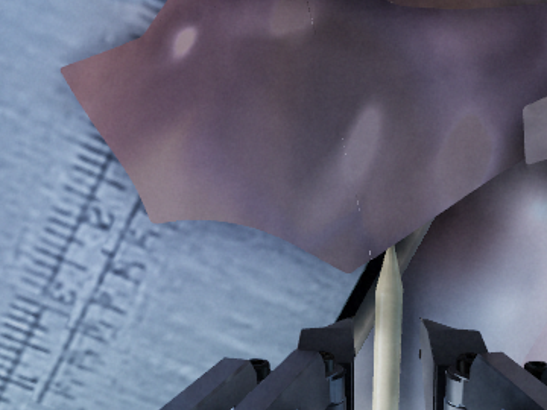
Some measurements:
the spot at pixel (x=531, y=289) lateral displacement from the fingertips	1.7 inches to the right
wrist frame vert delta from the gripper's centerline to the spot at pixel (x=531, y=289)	0.3 inches up
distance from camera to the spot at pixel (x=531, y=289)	9.5 inches
